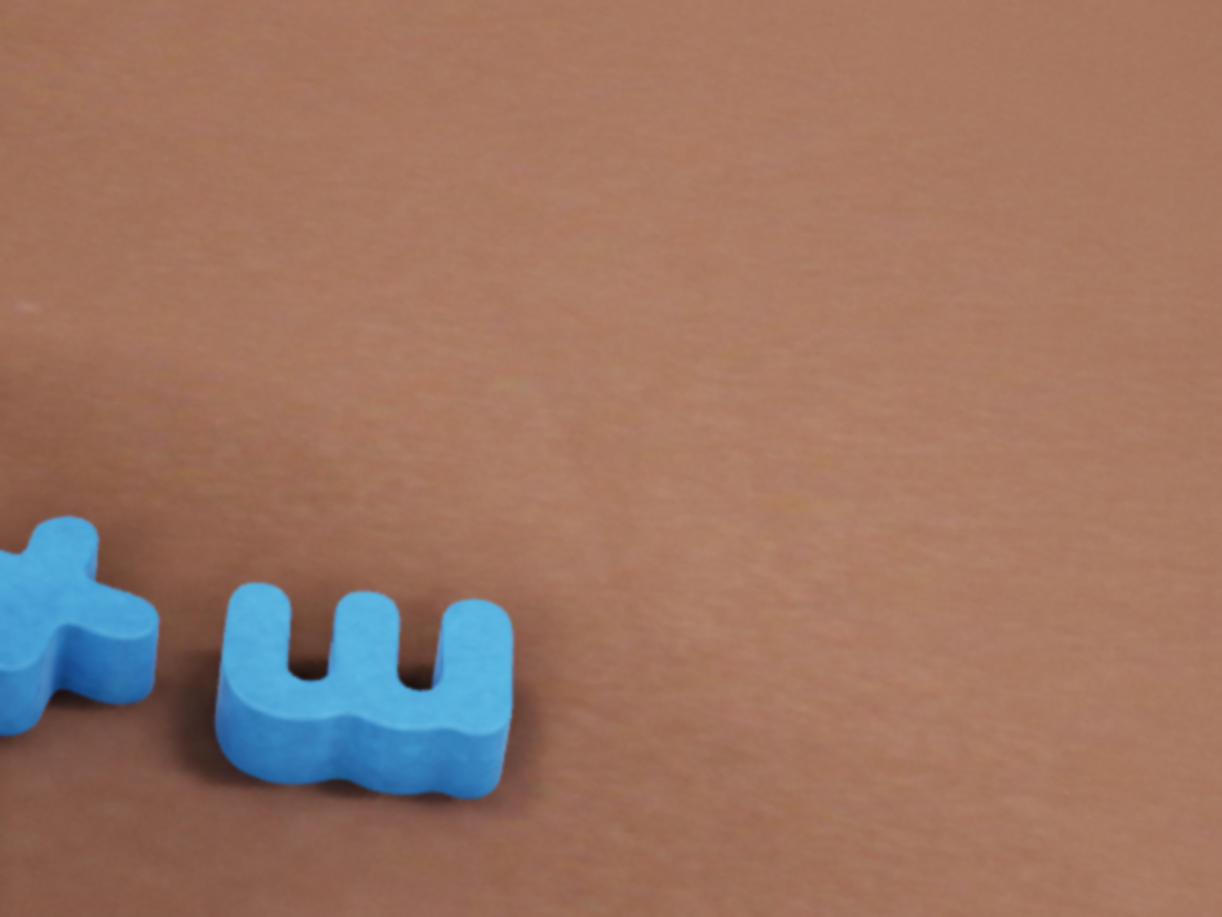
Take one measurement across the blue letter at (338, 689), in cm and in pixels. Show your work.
Actual span ≈ 3.5 cm
Edge pixels: (220, 680), (511, 703)
Span in pixels = sqrt((511 - 220)^2 + (703 - 680)^2) = 292 px
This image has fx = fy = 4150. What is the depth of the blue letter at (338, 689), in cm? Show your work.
Depth = focal length * actual span / span in pixels = 4150 * 3.5 / 292 = 49.7 cm
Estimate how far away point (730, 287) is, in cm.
58.6
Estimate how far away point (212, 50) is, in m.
0.61
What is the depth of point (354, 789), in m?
0.51
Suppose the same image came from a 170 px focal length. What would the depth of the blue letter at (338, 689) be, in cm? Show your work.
Depth = focal length * actual span / span in pixels = 170 * 3.5 / 292 = 2.0 cm
